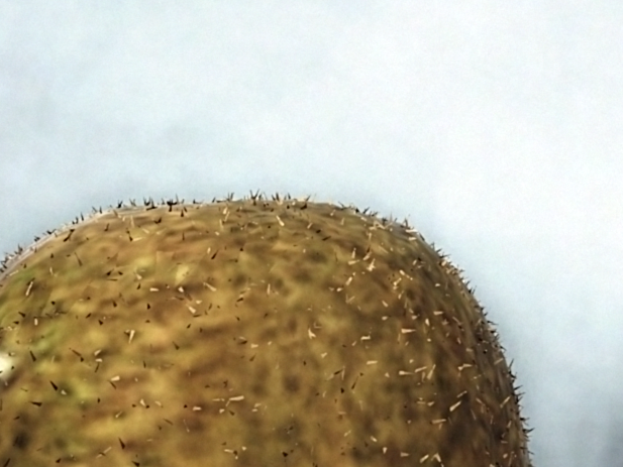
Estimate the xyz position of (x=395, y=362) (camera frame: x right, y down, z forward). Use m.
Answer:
(0.006, 0.009, 0.072)

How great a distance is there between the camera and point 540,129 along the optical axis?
12.3 centimetres

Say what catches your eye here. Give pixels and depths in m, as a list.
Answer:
- kiwi (318,343): 0.070 m

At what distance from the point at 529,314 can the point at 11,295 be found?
0.216 ft

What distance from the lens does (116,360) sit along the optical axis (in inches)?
2.78

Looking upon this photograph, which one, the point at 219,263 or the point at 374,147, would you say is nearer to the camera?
the point at 219,263

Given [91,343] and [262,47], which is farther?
[262,47]

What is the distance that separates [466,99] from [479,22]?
10 mm

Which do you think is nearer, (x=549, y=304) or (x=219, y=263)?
(x=219, y=263)

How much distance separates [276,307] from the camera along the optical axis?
0.234 feet

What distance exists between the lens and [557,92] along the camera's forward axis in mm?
124

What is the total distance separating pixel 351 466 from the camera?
0.224ft

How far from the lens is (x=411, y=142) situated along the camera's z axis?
4.83 inches

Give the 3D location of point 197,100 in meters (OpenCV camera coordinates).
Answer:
(-0.014, -0.016, 0.123)

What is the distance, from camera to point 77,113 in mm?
123

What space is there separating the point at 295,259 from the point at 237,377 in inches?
0.41

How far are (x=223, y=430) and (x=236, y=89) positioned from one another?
64 millimetres

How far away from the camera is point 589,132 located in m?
0.123
